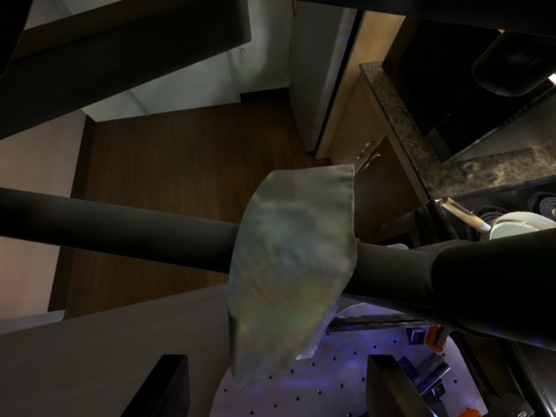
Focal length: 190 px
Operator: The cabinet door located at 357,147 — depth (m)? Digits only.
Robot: 1.199
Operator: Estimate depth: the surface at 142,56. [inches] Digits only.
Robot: 3.4
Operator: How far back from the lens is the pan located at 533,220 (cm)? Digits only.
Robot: 58.1
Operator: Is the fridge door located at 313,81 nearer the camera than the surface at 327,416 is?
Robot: no
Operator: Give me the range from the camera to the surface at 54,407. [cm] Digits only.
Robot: 31.4
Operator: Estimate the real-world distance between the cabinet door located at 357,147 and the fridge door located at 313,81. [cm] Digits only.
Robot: 52.7
